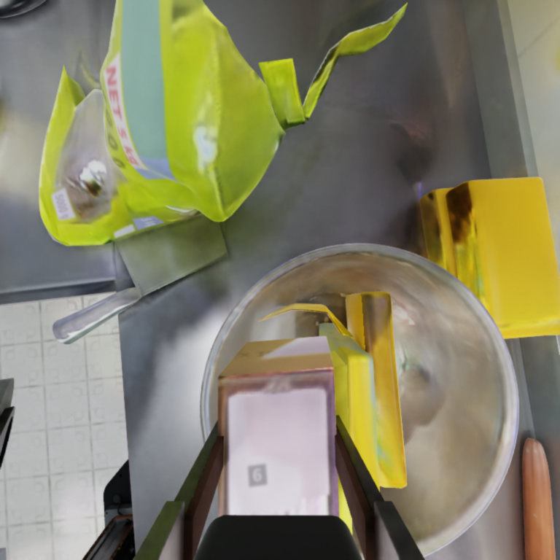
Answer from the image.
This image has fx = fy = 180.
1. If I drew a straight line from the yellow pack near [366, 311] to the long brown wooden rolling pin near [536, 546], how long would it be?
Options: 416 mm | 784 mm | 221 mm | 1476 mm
416 mm
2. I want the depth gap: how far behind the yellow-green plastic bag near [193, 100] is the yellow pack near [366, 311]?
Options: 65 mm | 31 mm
65 mm
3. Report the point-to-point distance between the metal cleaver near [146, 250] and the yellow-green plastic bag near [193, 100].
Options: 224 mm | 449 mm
224 mm
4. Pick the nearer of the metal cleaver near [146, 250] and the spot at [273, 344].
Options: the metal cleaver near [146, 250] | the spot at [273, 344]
the spot at [273, 344]
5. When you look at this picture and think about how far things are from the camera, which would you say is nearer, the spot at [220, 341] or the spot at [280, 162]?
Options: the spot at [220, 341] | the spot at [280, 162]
the spot at [220, 341]
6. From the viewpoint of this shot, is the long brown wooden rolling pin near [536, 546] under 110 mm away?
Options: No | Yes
No
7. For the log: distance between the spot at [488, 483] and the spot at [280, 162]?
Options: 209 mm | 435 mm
435 mm
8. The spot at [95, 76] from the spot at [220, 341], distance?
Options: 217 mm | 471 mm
471 mm
